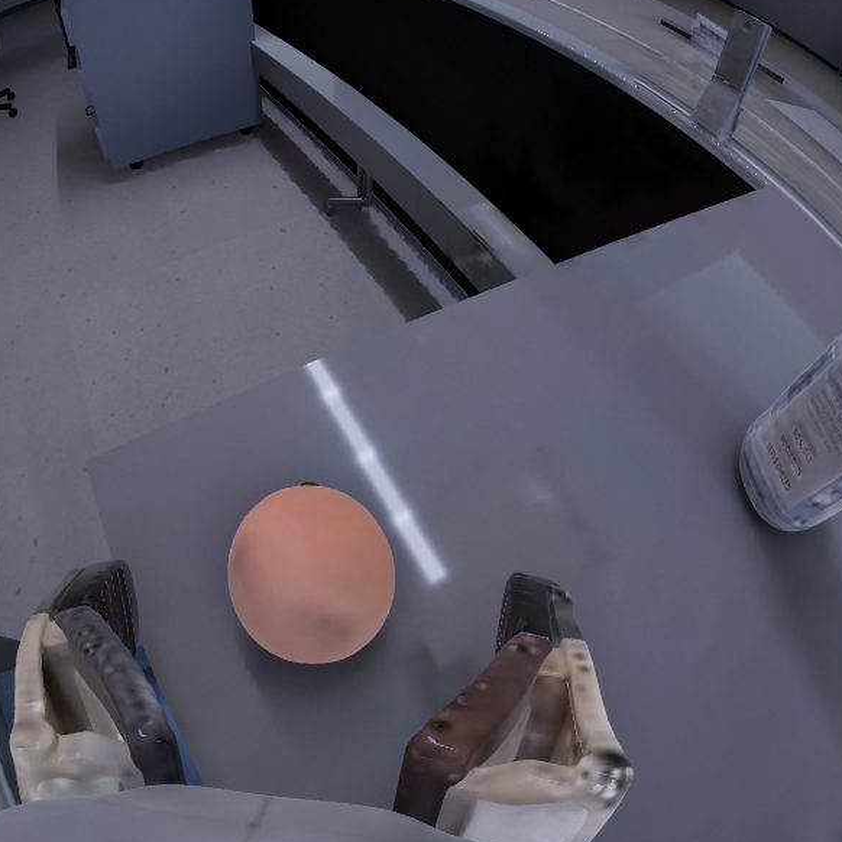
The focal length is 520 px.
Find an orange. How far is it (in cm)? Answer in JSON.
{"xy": [333, 589], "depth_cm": 13.6}
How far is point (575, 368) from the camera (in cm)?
24.4
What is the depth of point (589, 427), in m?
0.226
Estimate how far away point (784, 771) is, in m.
0.130
